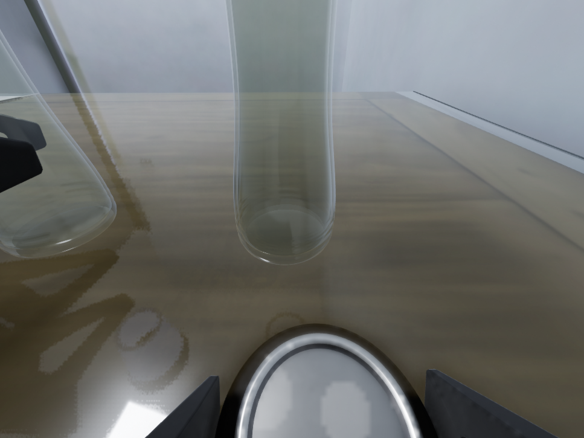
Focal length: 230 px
How far is the glass container @ (293, 23) displaced sideways from the gripper fingers (millimeters)?

9 millimeters left

Approach-axis distance from fingertips to the glass container @ (293, 23), please. In millimeters, please.

around 8 millimeters

In the gripper frame, how far must I translate up or down so I'm aligned with the glass container @ (293, 23) (millimeters)?

115 millimeters up

